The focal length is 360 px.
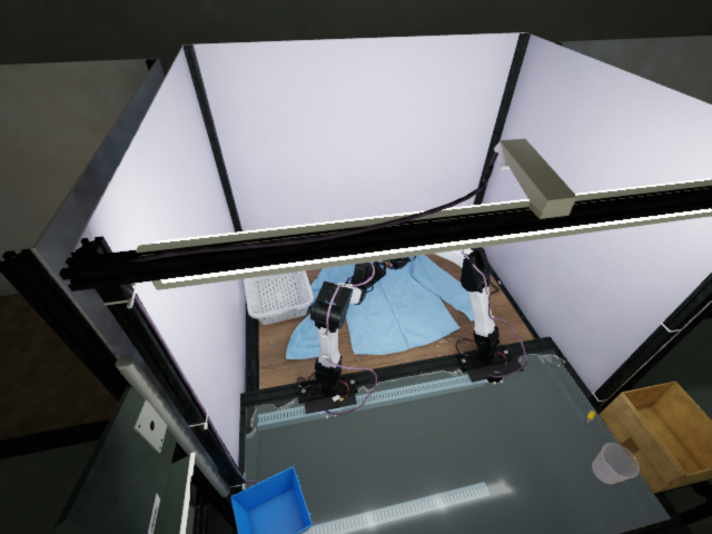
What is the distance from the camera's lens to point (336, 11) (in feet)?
7.88

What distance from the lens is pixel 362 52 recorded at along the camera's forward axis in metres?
1.32

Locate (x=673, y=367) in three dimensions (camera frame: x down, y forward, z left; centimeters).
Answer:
(38.6, 139.6, -121.9)

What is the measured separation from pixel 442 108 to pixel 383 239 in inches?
49.64

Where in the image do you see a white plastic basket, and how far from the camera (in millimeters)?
[299,310], 1511 millimeters

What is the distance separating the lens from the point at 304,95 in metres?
1.38

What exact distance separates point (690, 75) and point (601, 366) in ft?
4.84

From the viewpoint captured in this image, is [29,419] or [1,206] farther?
[1,206]

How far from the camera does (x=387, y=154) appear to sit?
1.61 metres

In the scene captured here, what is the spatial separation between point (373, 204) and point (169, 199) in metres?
1.09

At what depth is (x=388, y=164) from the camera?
5.409 feet

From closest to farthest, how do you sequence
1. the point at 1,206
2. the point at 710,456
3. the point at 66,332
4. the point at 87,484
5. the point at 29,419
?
1. the point at 87,484
2. the point at 66,332
3. the point at 710,456
4. the point at 29,419
5. the point at 1,206

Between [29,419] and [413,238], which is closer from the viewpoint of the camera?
[413,238]

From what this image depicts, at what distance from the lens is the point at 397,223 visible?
47.9cm

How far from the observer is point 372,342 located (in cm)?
146.8

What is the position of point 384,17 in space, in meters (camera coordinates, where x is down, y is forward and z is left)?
(-1.704, 2.482, -0.194)

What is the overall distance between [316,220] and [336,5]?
1.60 m

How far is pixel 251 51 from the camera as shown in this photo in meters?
1.25
